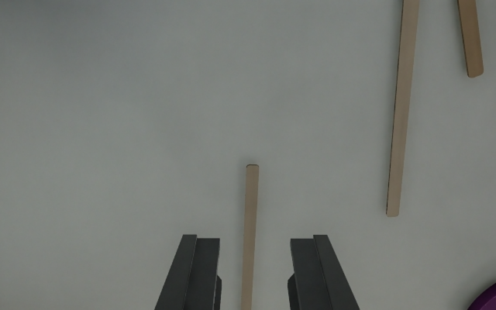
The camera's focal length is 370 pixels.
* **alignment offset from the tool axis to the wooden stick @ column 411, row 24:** right: 5.4 centimeters / up: 7.2 centimeters
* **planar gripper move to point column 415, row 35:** right: 5.6 centimeters / up: 6.9 centimeters
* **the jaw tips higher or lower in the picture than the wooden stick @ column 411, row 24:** lower
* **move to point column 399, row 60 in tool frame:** right: 5.2 centimeters / up: 6.0 centimeters / forward: 4.0 centimeters
